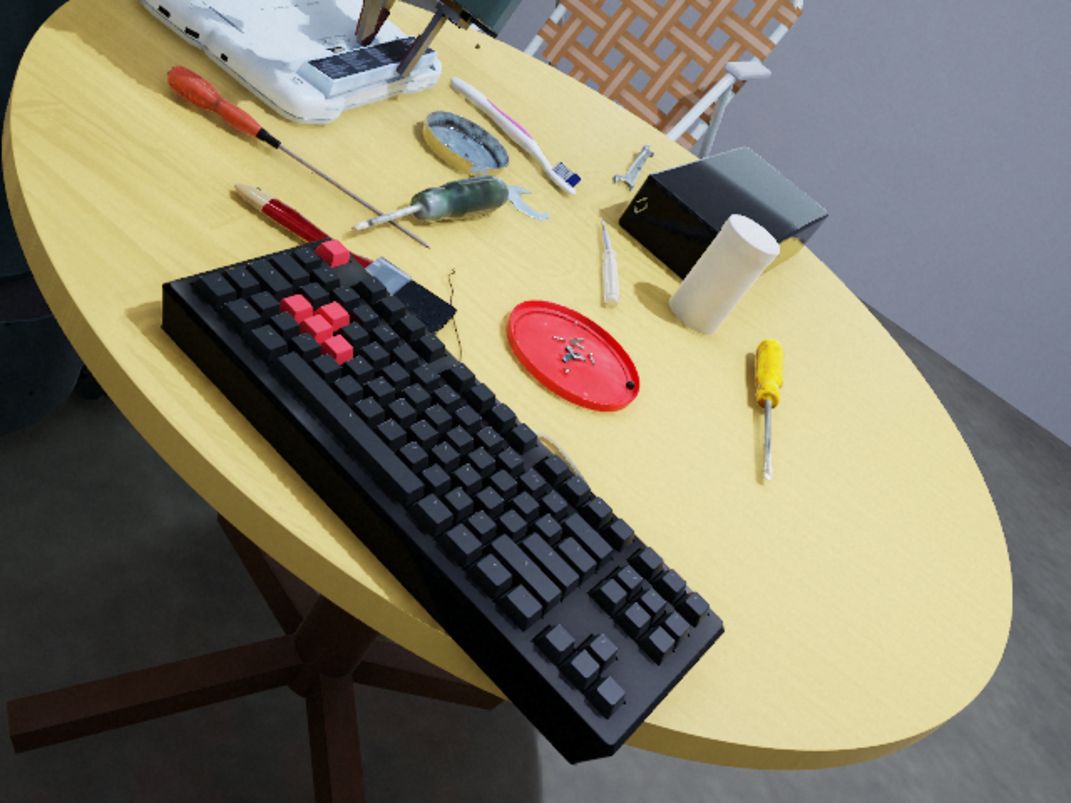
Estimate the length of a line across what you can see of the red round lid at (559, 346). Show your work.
Actual size ≈ 12.1 cm
Opposite edges: (512, 311), (632, 401)
Size in the image = sqrt((632 - 512)^2 + (401 - 311)^2) = 150 px
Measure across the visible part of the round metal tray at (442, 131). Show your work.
Actual size ≈ 8.7 cm
Opposite edges: (426, 122), (504, 168)
Size in the image = sqrt((504 - 426)^2 + (168 - 122)^2) = 91 px
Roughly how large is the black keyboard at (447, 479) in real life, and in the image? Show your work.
Actual size ≈ 36.3 cm
Opposite edges: (242, 261), (659, 705)
Size in the image = sqrt((659 - 242)^2 + (705 - 261)^2) = 609 px
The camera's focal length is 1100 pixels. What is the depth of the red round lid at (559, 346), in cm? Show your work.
Depth = focal length * actual size / size in the image = 1100 * 12.1 / 150 = 88.7 cm
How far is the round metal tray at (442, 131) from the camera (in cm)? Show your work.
Depth = focal length * actual size / size in the image = 1100 * 8.7 / 91 = 105.2 cm
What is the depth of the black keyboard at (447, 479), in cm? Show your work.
Depth = focal length * actual size / size in the image = 1100 * 36.3 / 609 = 65.6 cm
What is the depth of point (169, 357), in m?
0.645
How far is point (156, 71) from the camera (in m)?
0.874
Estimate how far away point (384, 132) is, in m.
1.002
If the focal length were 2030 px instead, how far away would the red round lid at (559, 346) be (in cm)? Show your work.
Depth = focal length * actual size / size in the image = 2030 * 12.1 / 150 = 163.8 cm
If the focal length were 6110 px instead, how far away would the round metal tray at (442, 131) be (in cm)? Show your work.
Depth = focal length * actual size / size in the image = 6110 * 8.7 / 91 = 584.1 cm
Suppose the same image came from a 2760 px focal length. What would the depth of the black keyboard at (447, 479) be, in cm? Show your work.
Depth = focal length * actual size / size in the image = 2760 * 36.3 / 609 = 164.5 cm
